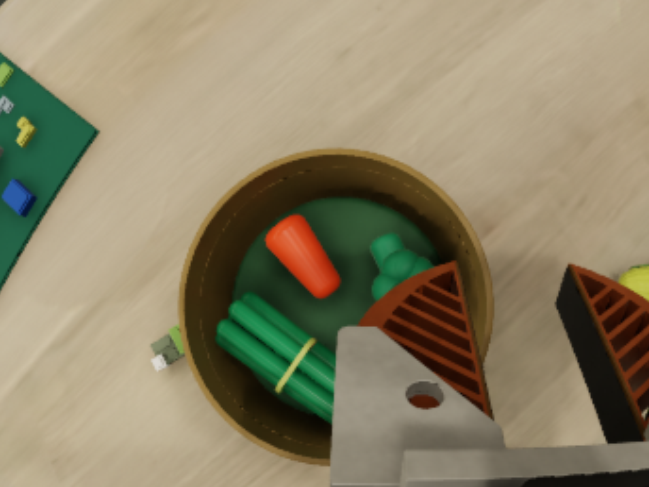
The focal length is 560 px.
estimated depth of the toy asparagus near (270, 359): 24.6cm
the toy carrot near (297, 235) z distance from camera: 24.8cm
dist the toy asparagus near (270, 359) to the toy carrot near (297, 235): 5.7cm
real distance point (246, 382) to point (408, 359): 15.1cm
